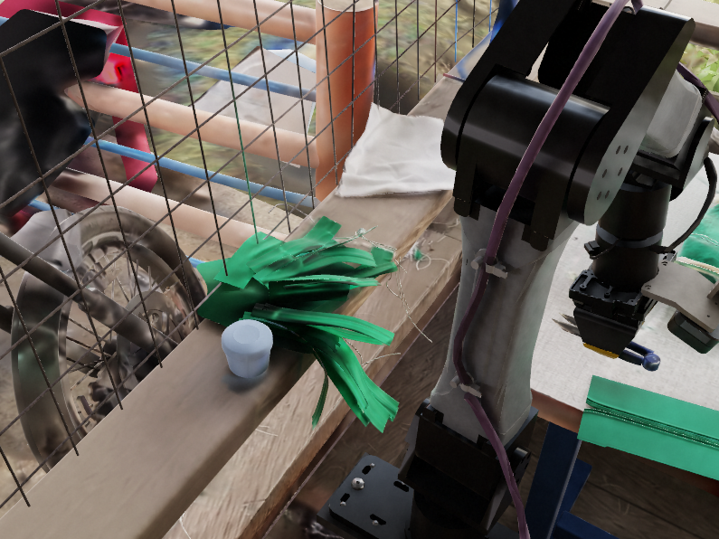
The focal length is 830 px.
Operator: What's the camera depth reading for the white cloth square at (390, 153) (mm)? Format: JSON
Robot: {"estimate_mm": 1030}
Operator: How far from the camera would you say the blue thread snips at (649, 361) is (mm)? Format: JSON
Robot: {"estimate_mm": 807}
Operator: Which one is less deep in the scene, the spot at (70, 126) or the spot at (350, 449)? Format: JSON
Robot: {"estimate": "spot at (350, 449)"}
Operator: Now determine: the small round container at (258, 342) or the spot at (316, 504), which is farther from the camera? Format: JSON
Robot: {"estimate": "spot at (316, 504)"}
